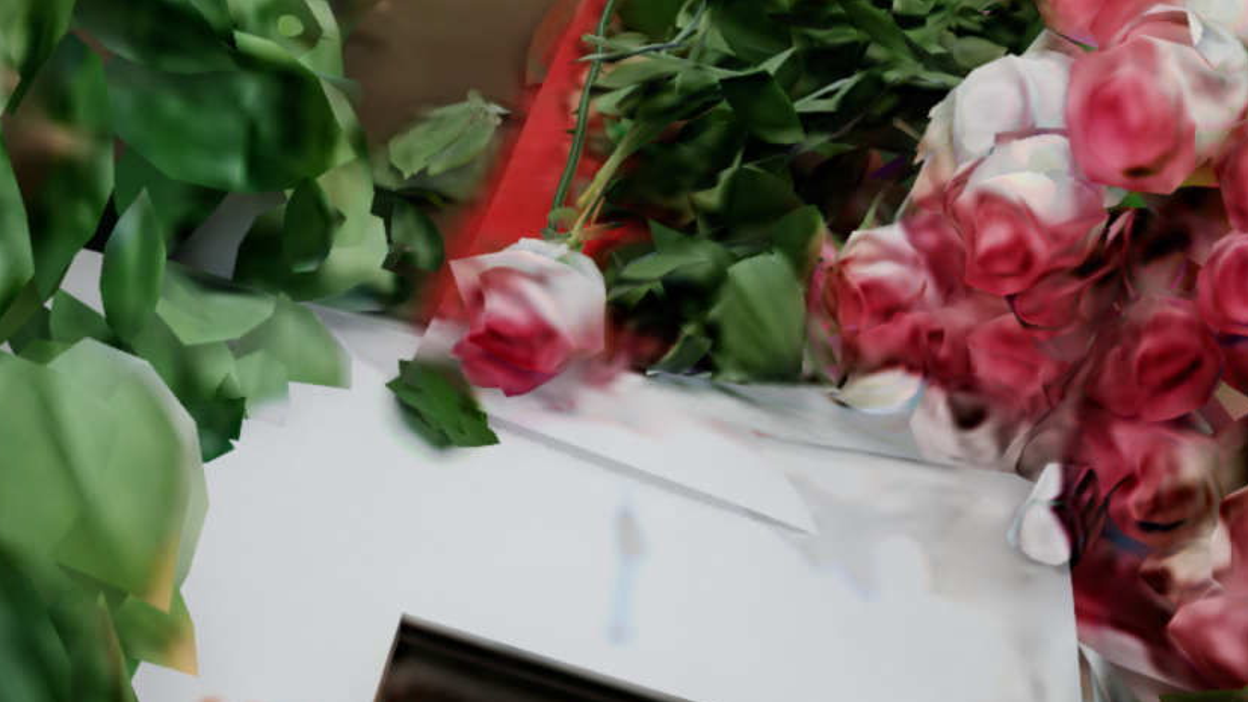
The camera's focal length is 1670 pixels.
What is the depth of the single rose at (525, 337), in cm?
53.3
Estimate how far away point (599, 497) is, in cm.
50.0
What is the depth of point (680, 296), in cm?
58.7
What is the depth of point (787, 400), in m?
0.56
